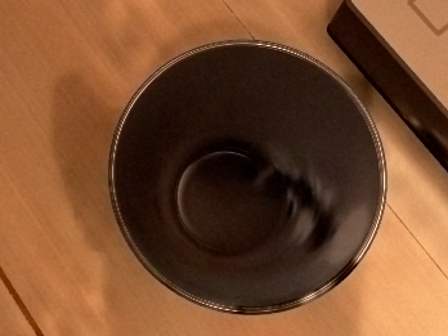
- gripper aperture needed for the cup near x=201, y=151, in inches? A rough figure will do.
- 3 in
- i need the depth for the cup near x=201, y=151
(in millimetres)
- 278 mm
